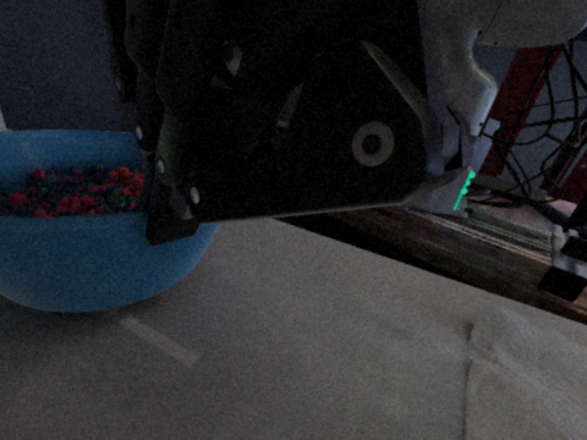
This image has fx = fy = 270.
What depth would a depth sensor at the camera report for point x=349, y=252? 11.1 inches
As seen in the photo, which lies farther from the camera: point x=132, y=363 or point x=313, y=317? point x=313, y=317
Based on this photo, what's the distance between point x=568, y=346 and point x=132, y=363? 10.8 inches
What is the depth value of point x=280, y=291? 7.8 inches
